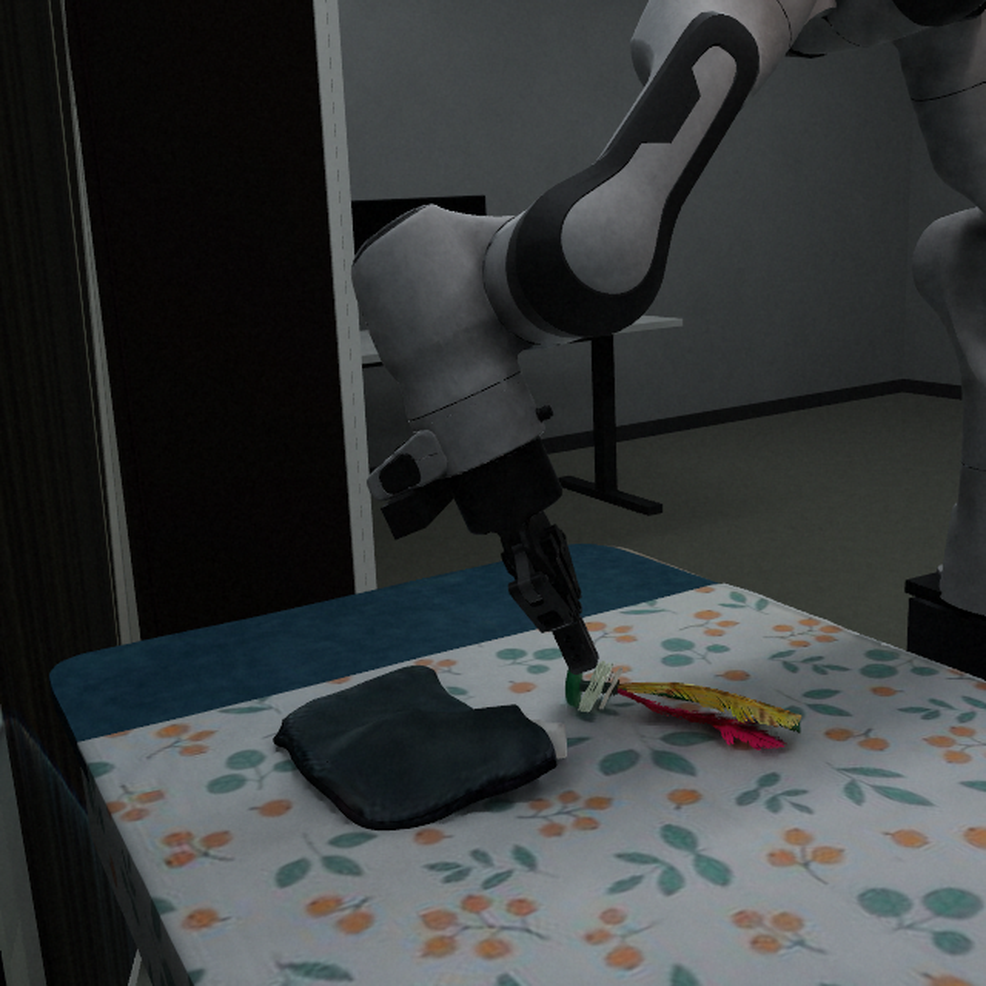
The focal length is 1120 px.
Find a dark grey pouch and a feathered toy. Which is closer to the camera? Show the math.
Dark grey pouch: pixel (424, 735), depth ≈ 82.3 cm
Feathered toy: pixel (661, 689), depth ≈ 91.6 cm
Comparison: 82.3 < 91.6
Closer to the camera: dark grey pouch
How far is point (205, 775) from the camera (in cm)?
86.8
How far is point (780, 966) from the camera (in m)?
0.617
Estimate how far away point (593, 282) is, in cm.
69.2
